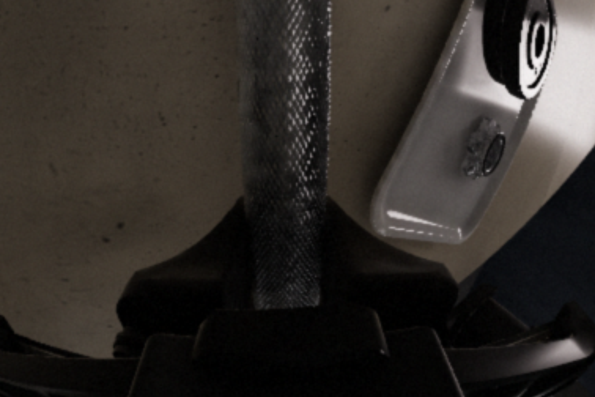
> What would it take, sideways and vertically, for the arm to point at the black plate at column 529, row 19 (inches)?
7 inches to the right, 4 inches up
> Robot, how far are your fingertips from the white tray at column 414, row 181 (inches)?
4 inches
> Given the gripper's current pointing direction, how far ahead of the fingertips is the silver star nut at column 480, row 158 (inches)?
3 inches
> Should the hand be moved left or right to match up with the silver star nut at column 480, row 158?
right
